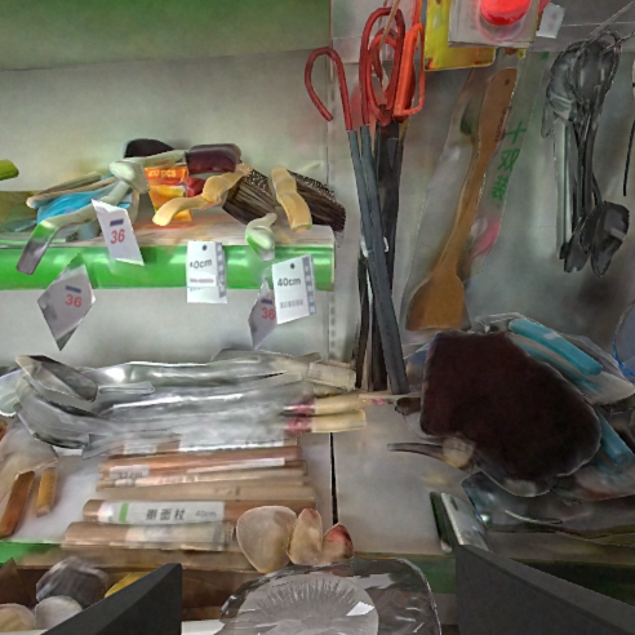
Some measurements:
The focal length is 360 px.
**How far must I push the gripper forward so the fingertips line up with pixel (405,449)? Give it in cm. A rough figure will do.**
41 centimetres

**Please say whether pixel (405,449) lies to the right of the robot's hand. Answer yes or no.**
yes

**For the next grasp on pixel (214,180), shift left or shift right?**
left

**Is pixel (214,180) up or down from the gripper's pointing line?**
up

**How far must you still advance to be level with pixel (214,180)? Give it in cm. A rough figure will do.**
27 centimetres

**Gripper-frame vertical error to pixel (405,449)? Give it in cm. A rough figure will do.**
down: 13 centimetres

